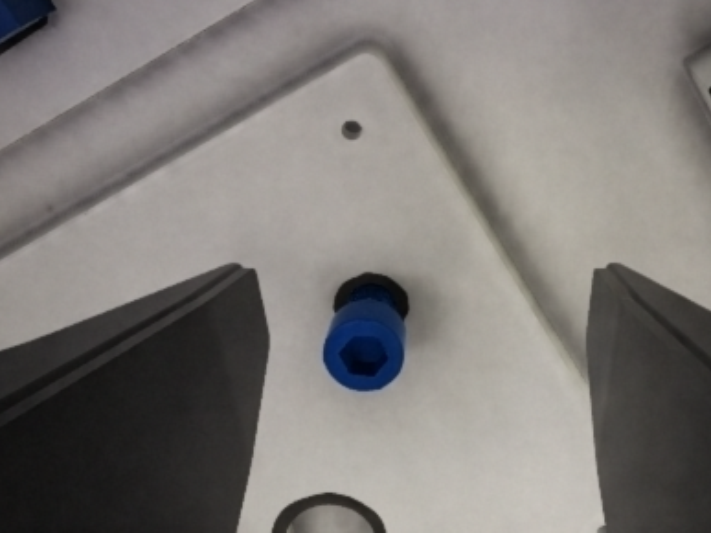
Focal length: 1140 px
* **the small blue cylinder sideways correction (cm; count right as positive):** -1.4
* **left or right from the jaws to the spot at pixel 46,239:** left
* **the small blue cylinder approach depth from the fingertips (cm):** 4.4
